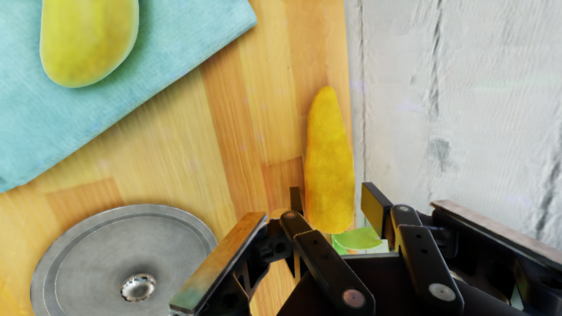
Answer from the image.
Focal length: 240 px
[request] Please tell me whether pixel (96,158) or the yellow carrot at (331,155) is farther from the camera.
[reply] The yellow carrot at (331,155)
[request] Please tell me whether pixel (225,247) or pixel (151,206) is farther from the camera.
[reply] Pixel (151,206)
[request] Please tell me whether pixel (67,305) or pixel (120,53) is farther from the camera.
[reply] Pixel (67,305)
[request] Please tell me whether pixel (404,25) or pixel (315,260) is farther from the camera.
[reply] Pixel (404,25)
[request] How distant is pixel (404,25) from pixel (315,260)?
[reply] 5.5 inches
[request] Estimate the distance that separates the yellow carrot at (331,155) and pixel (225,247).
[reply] 3.7 inches
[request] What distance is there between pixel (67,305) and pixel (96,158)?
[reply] 3.5 inches
